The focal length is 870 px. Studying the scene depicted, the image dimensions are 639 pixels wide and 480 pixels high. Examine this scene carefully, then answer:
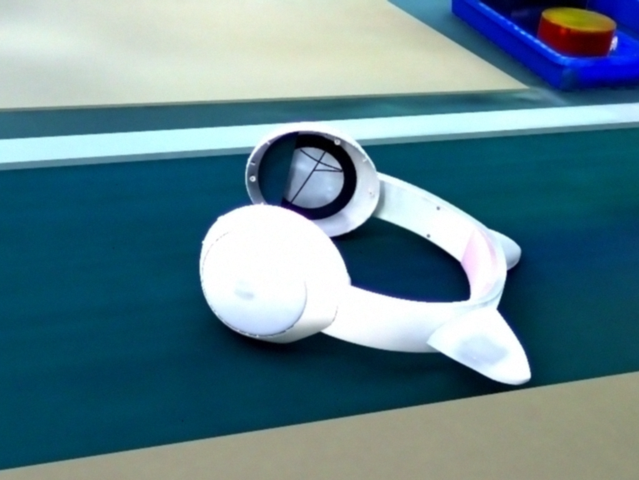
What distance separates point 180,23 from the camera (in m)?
0.94

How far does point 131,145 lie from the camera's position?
2.246 ft

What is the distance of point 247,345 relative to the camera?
1.629ft

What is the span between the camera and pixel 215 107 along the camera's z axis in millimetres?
767

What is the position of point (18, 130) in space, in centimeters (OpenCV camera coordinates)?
(-24.2, -8.8, 69.7)

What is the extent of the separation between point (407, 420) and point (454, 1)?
76.6 centimetres

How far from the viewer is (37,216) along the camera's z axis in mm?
595

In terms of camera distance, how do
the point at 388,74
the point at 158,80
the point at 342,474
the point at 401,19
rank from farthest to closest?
the point at 401,19 > the point at 388,74 > the point at 158,80 > the point at 342,474

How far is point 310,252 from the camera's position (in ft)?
1.50

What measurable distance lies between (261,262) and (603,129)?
1.533 ft

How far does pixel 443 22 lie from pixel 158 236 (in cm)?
57.2

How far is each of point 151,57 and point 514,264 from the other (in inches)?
17.40

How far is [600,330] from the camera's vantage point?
1.763 ft

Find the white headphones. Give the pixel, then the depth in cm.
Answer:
(294, 287), 45.9 cm

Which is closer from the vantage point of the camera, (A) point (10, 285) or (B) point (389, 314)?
(B) point (389, 314)

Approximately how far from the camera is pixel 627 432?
39.2cm

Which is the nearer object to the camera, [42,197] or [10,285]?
[10,285]

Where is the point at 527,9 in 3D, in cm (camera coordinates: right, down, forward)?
(23.2, -25.6, 96.8)
